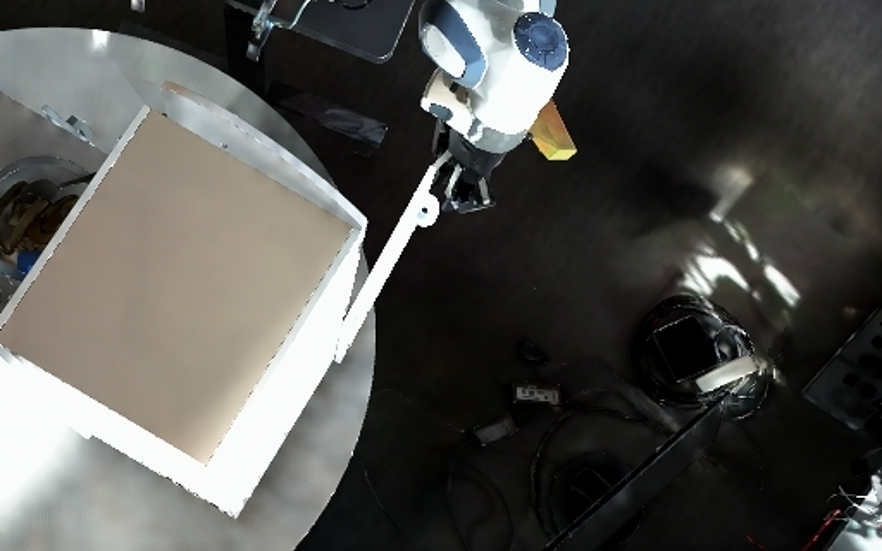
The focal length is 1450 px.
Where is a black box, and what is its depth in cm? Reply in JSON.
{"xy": [695, 353], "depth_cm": 306.4}
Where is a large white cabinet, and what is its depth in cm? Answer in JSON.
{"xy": [228, 278], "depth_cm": 143.2}
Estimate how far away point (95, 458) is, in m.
2.185
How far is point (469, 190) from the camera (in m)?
1.839
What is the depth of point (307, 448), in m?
2.224
